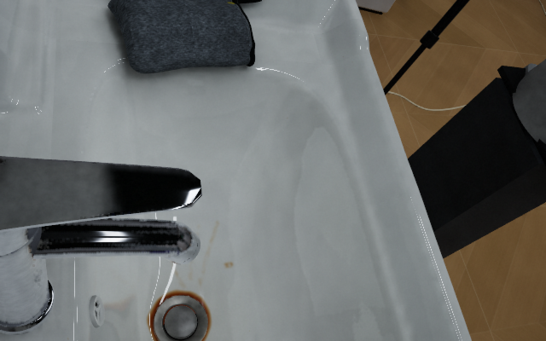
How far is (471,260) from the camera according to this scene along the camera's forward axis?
1504 millimetres

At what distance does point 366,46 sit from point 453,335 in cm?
36.9

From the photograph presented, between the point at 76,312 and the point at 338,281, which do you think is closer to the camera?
the point at 76,312

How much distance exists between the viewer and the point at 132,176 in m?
0.240

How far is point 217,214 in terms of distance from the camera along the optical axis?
59.9cm

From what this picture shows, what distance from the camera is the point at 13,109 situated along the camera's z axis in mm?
447

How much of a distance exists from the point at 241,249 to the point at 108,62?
10.48 inches

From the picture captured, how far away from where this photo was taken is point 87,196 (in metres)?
0.228

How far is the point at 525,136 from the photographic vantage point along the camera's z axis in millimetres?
617

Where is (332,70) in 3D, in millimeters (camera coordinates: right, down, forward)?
(78, -132, 623)

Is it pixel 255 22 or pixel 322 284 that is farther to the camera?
pixel 255 22

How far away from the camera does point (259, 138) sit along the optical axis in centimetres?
61.4

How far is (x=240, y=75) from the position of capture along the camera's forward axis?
58.0 cm

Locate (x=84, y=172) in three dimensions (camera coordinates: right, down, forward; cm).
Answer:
(-9.3, 0.1, 23.4)

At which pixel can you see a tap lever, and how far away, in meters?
(86,196), 0.228 meters

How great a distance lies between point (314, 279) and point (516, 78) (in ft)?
1.330

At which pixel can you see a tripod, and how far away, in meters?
(450,14), 1.425 meters

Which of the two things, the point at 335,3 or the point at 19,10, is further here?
the point at 335,3

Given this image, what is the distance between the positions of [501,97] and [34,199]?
619 millimetres
